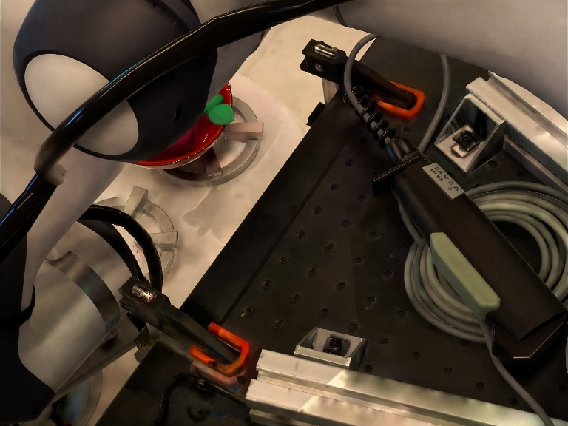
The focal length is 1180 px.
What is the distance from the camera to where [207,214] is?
1321mm

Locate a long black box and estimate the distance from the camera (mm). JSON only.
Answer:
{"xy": [427, 193], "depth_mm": 868}

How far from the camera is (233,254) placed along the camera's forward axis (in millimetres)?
925

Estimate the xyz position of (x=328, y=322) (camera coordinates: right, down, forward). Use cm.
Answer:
(3.3, 8.0, 87.3)

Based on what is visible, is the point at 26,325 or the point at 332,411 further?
the point at 26,325

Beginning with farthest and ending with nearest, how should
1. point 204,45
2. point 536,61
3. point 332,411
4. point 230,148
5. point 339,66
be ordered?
point 230,148
point 339,66
point 332,411
point 204,45
point 536,61

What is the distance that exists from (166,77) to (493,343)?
1.104 feet

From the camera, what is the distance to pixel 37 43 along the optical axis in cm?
59.1

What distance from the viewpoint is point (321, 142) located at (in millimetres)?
973

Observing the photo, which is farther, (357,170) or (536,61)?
(357,170)

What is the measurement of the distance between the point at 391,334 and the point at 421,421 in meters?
0.095

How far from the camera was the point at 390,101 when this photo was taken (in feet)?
3.163

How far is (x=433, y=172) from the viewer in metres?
0.878

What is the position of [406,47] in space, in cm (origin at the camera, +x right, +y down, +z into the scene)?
(10.5, -14.2, 101.8)

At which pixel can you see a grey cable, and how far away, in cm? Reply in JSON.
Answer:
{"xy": [424, 146], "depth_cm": 93.1}

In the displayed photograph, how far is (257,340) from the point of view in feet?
2.856

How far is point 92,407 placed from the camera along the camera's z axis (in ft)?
3.958

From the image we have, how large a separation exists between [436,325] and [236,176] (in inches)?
20.89

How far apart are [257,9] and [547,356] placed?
1.264 ft
